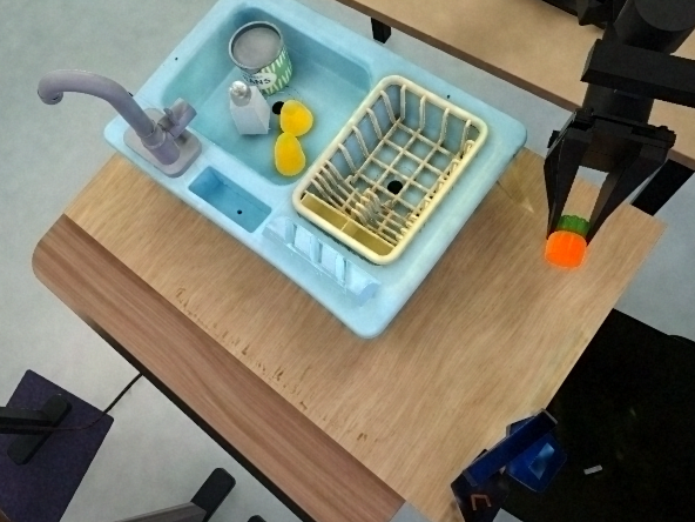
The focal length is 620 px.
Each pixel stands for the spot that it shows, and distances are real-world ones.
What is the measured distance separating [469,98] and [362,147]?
12.4 cm

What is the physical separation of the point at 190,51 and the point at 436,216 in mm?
353

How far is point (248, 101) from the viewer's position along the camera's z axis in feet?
2.217

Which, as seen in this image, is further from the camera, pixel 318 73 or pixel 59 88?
pixel 318 73

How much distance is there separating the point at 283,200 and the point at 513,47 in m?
0.391

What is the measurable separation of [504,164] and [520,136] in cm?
3.4

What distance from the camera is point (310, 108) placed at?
0.733m

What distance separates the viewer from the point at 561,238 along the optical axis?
1.915 feet

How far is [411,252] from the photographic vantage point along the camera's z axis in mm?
610

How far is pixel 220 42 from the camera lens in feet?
2.400

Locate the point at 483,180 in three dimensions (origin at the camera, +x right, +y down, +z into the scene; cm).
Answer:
(13.4, -8.0, 62.2)

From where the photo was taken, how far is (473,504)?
60.1 centimetres

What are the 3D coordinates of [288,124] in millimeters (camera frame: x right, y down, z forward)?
(-68, -158, 705)

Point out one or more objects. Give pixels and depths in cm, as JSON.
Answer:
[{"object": "blue clamp", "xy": [538, 467], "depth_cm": 55.5}, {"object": "salt shaker", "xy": [247, 105], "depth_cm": 67.9}, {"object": "yellow dish rack", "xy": [310, 206], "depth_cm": 65.4}, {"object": "toy vegetable", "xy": [571, 241], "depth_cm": 58.0}, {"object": "gray faucet spout", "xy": [56, 86], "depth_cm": 53.0}]

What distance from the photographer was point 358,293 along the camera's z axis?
58.5 cm

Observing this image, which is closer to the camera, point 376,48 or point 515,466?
point 515,466

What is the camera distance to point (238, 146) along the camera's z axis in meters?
0.731
